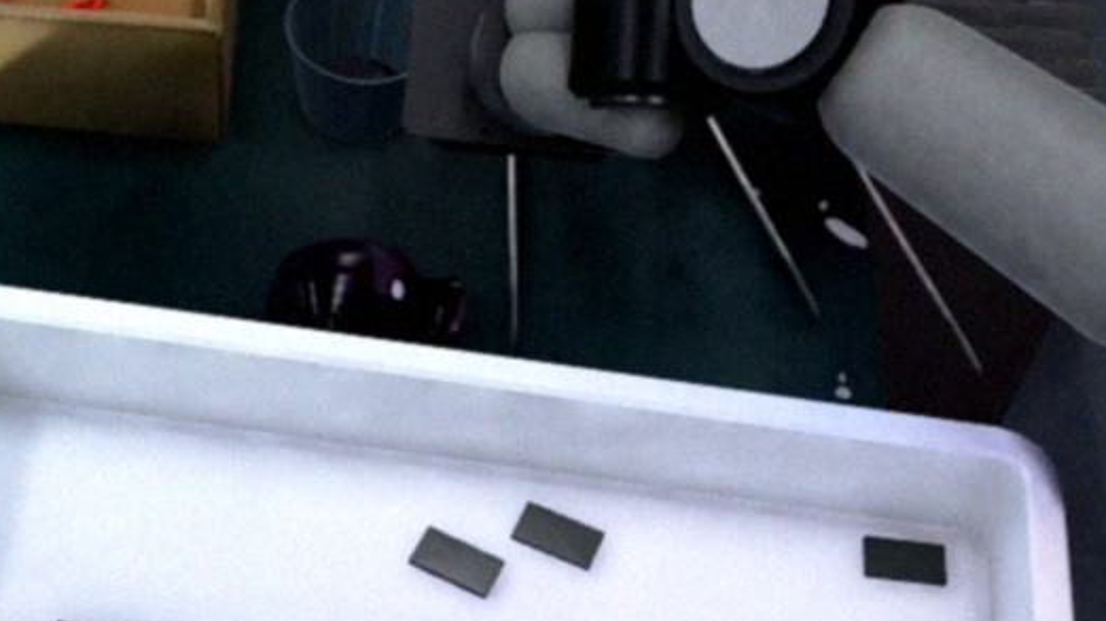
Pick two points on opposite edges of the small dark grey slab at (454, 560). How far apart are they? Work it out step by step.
True size ≈ 2.8 cm
Opposite edges: (417, 543), (495, 580)
Size in the image = √((495 − 417)² + (580 − 543)²) = 86 px
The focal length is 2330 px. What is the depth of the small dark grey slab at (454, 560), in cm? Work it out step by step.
Distance from the camera = focal length × true size / size in the image = 2330 × 2.8 / 86 = 75.9 cm
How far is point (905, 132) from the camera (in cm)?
70.2
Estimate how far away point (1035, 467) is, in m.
0.765
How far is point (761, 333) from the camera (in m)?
0.963
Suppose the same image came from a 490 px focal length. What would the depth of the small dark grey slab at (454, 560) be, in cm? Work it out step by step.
Distance from the camera = focal length × true size / size in the image = 490 × 2.8 / 86 = 16.0 cm
